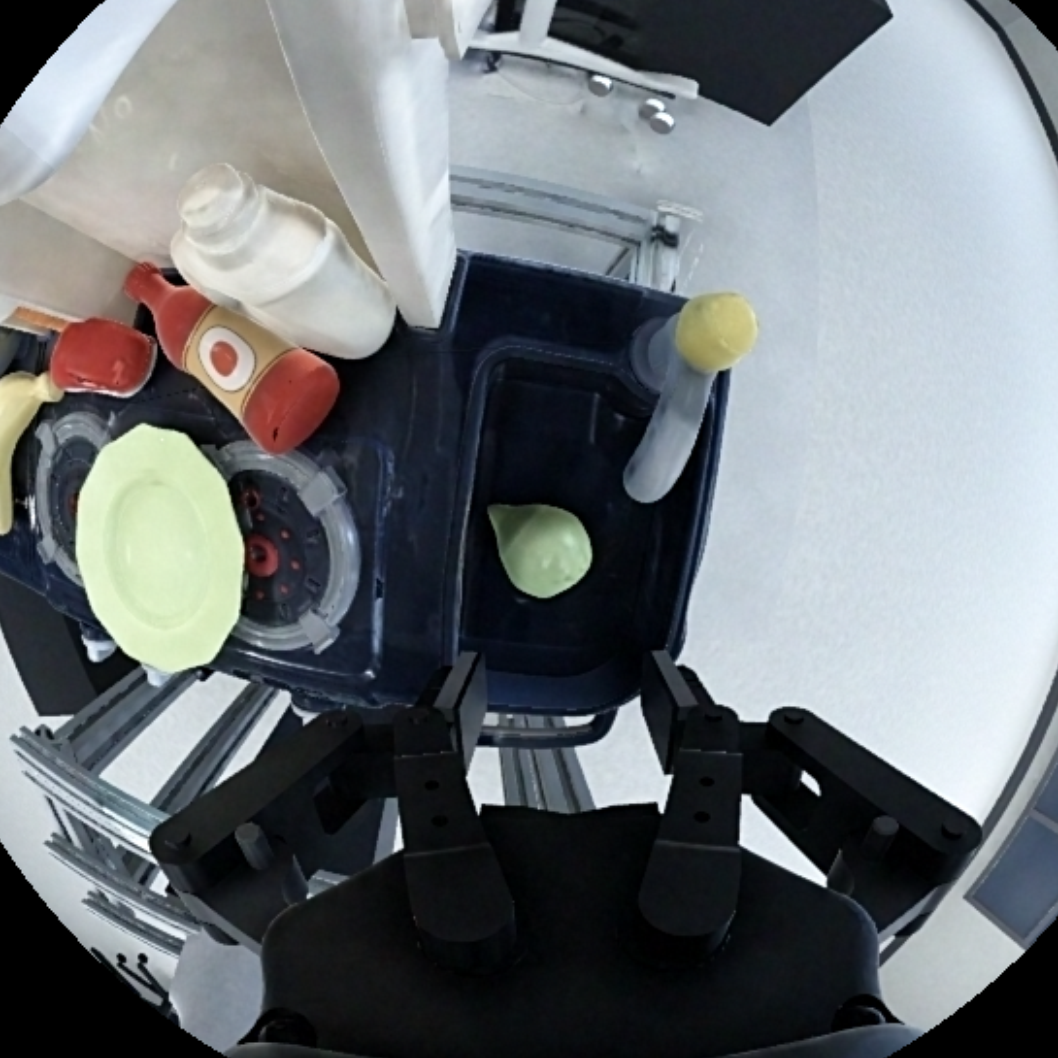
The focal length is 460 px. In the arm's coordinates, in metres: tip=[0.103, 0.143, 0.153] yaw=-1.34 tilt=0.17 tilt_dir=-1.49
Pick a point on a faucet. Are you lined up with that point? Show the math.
Faucet: at (690, 365)
Going straight down, the gripper lands at: (536, 612)
Offset right in the image ≈ 0.039 m
Offset up in the image ≈ 0.098 m
Image right, in the arm's axes = (cos(yaw), sin(yaw)) = (cos(-1.34), sin(-1.34)) = (0.229, -0.973)
Image up, in the arm's axes = (-sin(yaw), cos(yaw)) = (0.973, 0.229)
Move = offset right × image right + offset up × image up = 0.039 × (0.229, -0.973) + 0.098 × (0.973, 0.229) = (0.104, -0.016) m
Target = tip + move = (0.103, 0.143) + (0.104, -0.016) = (0.207, 0.127) m
Distance to move = √(0.104² + (-0.016)²) = 0.105 m
Lined up (within 0.02 m)? 0.105 ≥ 0.02, so no
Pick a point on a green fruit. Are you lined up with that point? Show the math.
Green fruit: at (538, 552)
Going straight down, the gripper lands at: (536, 612)
Offset right in the image ≈ -0.003 m
Offset up in the image ≈ 0.036 m
Image right, in the arm's axes = (cos(yaw), sin(yaw)) = (cos(-1.34), sin(-1.34)) = (0.229, -0.973)
Image up, in the arm's axes = (-sin(yaw), cos(yaw)) = (0.973, 0.229)
Move = offset right × image right + offset up × image up = -0.003 × (0.229, -0.973) + 0.036 × (0.973, 0.229) = (0.034, 0.011) m
Target = tip + move = (0.103, 0.143) + (0.034, 0.011) = (0.137, 0.154) m
Distance to move = √(0.034² + 0.011²) = 0.036 m
Lined up (within 0.02 m)? 0.036 ≥ 0.02, so no
